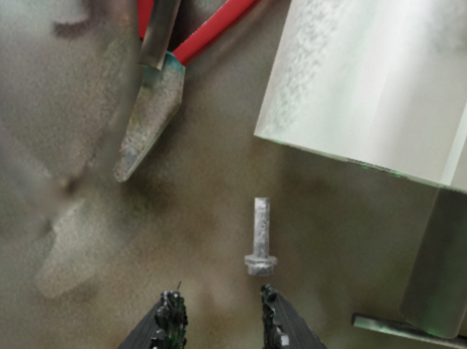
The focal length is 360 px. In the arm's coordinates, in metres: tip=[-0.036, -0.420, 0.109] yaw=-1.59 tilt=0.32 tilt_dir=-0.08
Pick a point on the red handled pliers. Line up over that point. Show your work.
Red handled pliers: at (155, 111)
Spot straight below the gripper: (221, 248)
Gap right in the picture ≈ -0.023 m
Gap up in the picture ≈ 0.055 m
Picture right, in the arm's axes = (cos(yaw), sin(yaw)) = (cos(-1.59), sin(-1.59)) = (-0.019, -1.000)
Picture up, in the arm's axes = (-sin(yaw), cos(yaw)) = (1.000, -0.019)
Move = gap right × picture right + gap up × picture up = -0.023 × (-0.019, -1.000) + 0.055 × (1.000, -0.019) = (0.055, 0.022) m
Target = tip + move = (-0.036, -0.420) + (0.055, 0.022) = (0.019, -0.398) m
Length of the move = √(0.055² + 0.022²) = 0.059 m
Lined up to begin with (within 0.02 m)? 0.059 ≥ 0.02, so no
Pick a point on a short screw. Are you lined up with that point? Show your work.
Short screw: at (261, 230)
Spot straight below the gripper: (221, 248)
Gap right in the picture ≈ 0.015 m
Gap up in the picture ≈ 0.008 m
Picture right, in the arm's axes = (cos(yaw), sin(yaw)) = (cos(-1.59), sin(-1.59)) = (-0.019, -1.000)
Picture up, in the arm's axes = (-sin(yaw), cos(yaw)) = (1.000, -0.019)
Move = gap right × picture right + gap up × picture up = 0.015 × (-0.019, -1.000) + 0.008 × (1.000, -0.019) = (0.008, -0.015) m
Target = tip + move = (-0.036, -0.420) + (0.008, -0.015) = (-0.028, -0.435) m
Length of the move = √(0.008² + (-0.015)²) = 0.017 m
Lined up (within 0.02 m)? 0.017 < 0.02, so yes
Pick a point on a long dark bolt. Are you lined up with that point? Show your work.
Long dark bolt: at (163, 9)
Spot straight below the gripper: (221, 248)
Gap right in the picture ≈ -0.017 m
Gap up in the picture ≈ 0.089 m
Picture right, in the arm's axes = (cos(yaw), sin(yaw)) = (cos(-1.59), sin(-1.59)) = (-0.019, -1.000)
Picture up, in the arm's axes = (-sin(yaw), cos(yaw)) = (1.000, -0.019)
Move = gap right × picture right + gap up × picture up = -0.017 × (-0.019, -1.000) + 0.089 × (1.000, -0.019) = (0.089, 0.015) m
Target = tip + move = (-0.036, -0.420) + (0.089, 0.015) = (0.053, -0.405) m
Length of the move = √(0.089² + 0.015²) = 0.090 m
Lined up (within 0.02 m)? 0.090 ≥ 0.02, so no
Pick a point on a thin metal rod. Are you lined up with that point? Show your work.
Thin metal rod: at (457, 342)
Spot straight below the gripper: (221, 248)
Gap right in the picture ≈ 0.094 m
Gap up in the picture ≈ -0.042 m
Picture right, in the arm's axes = (cos(yaw), sin(yaw)) = (cos(-1.59), sin(-1.59)) = (-0.019, -1.000)
Picture up, in the arm's axes = (-sin(yaw), cos(yaw)) = (1.000, -0.019)
Move = gap right × picture right + gap up × picture up = 0.094 × (-0.019, -1.000) + (-0.042) × (1.000, -0.019) = (-0.044, -0.093) m
Target = tip + move = (-0.036, -0.420) + (-0.044, -0.093) = (-0.080, -0.513) m
Length of the move = √((-0.044)² + (-0.093)²) = 0.103 m
Lined up (within 0.02 m)? 0.103 ≥ 0.02, so no
